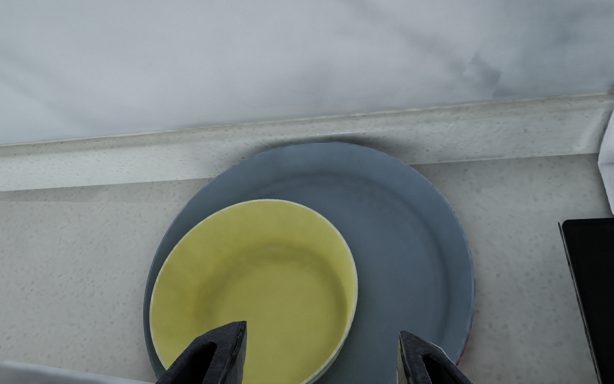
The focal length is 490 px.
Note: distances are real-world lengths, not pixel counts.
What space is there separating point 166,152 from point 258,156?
7.5cm

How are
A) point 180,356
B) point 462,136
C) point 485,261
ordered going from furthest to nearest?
point 462,136 > point 485,261 > point 180,356

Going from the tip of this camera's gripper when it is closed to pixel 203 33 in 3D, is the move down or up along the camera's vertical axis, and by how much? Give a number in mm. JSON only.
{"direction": "up", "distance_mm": 127}

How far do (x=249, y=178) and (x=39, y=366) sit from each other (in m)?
0.18

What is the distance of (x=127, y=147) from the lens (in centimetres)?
37.3

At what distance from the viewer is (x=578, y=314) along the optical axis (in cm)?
28.5

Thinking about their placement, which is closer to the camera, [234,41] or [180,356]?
[180,356]

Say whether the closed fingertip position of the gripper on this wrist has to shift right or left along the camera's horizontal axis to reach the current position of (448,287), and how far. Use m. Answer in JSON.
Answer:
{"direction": "right", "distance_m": 0.084}

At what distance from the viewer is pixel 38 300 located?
0.36 meters

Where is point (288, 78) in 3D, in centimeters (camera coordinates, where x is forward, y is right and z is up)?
(32.1, -1.2, 7.4)

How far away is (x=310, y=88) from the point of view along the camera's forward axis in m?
0.33

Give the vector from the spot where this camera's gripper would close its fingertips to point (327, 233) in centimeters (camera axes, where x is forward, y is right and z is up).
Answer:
(19.8, 1.2, 0.6)

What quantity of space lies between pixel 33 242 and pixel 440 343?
324 mm

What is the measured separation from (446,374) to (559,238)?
27.3cm

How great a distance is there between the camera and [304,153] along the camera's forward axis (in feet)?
1.15

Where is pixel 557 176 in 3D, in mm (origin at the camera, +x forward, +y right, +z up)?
(337, 172, 11)

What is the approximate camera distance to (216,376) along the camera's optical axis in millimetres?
75

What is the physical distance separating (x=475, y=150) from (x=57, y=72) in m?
0.29

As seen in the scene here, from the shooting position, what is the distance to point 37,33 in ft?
0.99

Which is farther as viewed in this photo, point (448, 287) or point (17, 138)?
point (17, 138)

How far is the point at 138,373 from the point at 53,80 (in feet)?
0.68

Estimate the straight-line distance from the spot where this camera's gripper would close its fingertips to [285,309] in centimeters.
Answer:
22.0

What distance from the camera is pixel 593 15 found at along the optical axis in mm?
267

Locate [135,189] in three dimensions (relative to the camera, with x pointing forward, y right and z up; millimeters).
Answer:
(407, -142, 2)

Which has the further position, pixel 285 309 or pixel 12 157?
pixel 12 157

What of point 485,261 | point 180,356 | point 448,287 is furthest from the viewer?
point 485,261

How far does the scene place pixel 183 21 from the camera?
11.33 inches
